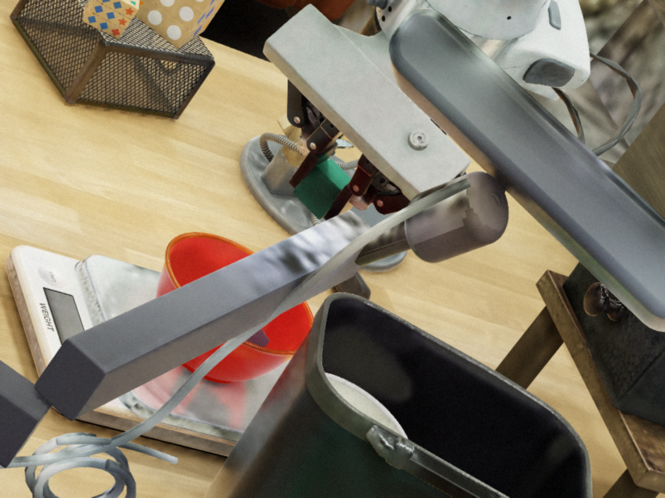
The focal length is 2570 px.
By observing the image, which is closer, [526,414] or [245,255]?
[526,414]

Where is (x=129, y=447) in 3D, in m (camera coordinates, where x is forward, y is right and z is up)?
(1.105, -0.087, -0.086)

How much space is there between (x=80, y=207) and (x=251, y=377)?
21.4cm

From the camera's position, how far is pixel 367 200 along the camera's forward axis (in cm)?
160.7

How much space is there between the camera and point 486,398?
5.090 feet

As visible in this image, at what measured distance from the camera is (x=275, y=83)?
2098mm

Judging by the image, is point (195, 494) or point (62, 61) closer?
point (195, 494)

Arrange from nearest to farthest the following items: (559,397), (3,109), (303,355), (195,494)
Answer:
(303,355) → (195,494) → (3,109) → (559,397)

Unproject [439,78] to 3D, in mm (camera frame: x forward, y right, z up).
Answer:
(1080, 45, 72)

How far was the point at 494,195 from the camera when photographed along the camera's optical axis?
3.562 ft

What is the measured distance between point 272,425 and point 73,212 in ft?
1.138

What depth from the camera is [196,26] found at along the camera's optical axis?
189.9 centimetres

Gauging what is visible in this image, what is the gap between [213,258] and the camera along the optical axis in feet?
5.515

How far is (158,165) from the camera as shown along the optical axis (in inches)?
73.97

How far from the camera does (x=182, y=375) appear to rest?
162.4 cm

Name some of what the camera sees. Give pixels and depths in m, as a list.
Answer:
- green block (321, 196): 1.626 m
- black wire basket (108, 78): 1.873 m

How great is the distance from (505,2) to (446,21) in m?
0.351

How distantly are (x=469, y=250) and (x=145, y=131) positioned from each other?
2.776 feet
